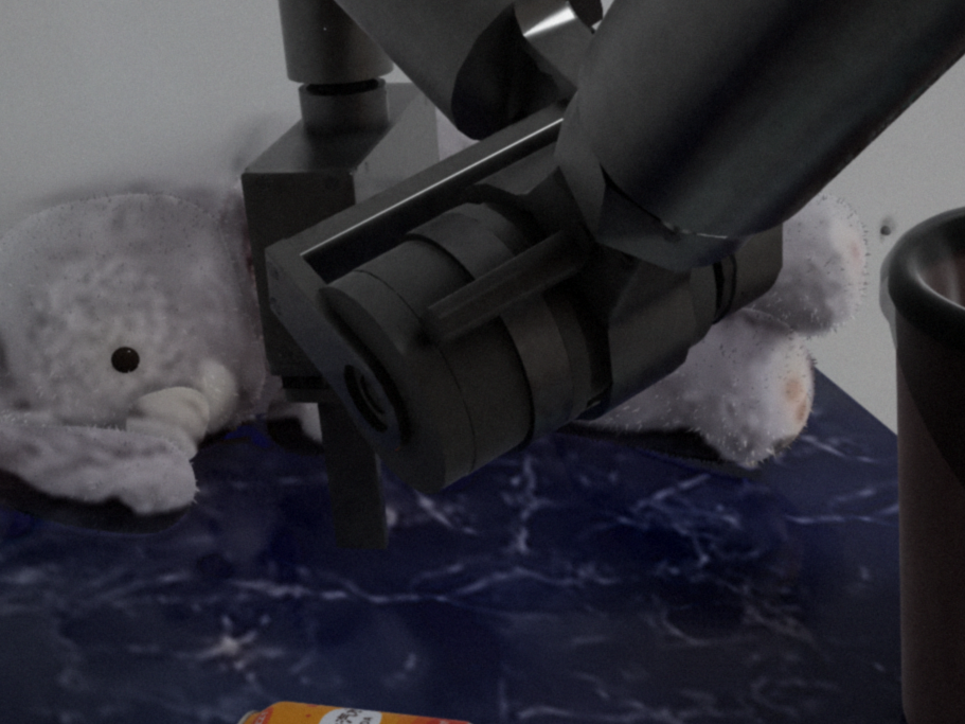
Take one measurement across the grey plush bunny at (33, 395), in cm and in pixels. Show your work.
True size ≈ 20.9 cm
Endpoints: (16, 224), (47, 523)
Apparent size = sqrt((47 - 16)^2 + (523 - 224)^2) = 301 px
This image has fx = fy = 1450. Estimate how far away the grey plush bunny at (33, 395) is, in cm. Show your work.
Distance from the camera = focal length * true size / apparent size = 1450 * 20.9 / 301 = 100.7 cm
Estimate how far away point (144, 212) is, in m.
1.01
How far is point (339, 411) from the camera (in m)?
0.61
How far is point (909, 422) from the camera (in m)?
0.64
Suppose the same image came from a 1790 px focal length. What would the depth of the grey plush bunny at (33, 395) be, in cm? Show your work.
Distance from the camera = focal length * true size / apparent size = 1790 * 20.9 / 301 = 124.3 cm
